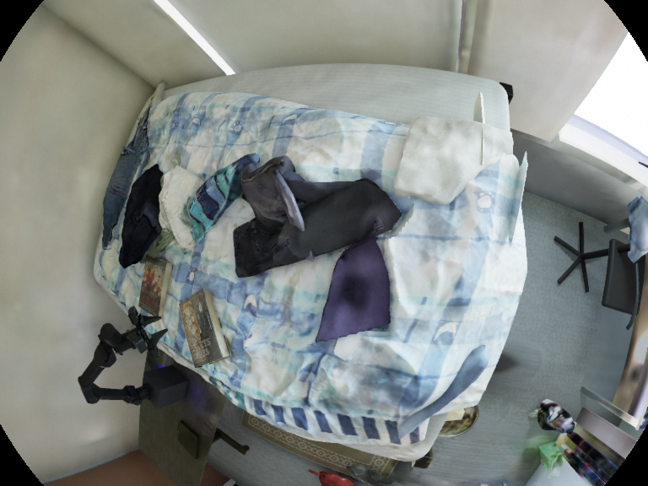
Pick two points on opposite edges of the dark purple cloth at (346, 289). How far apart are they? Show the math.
Real span ≈ 19.5 cm
Edges: (338, 258), (358, 332)
Span in pixels = sqrt((358 - 338)^2 + (332 - 258)^2) = 77 px
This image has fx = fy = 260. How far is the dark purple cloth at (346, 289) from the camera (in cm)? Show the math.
Distance from the camera = focal length * real span / span in pixels = 260 * 19.5 / 77 = 65.8 cm
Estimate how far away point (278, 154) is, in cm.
73.9
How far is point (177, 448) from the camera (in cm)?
103.5
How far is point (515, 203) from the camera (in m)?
0.519
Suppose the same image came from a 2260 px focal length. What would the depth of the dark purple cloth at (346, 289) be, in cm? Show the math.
Distance from the camera = focal length * real span / span in pixels = 2260 * 19.5 / 77 = 572.3 cm
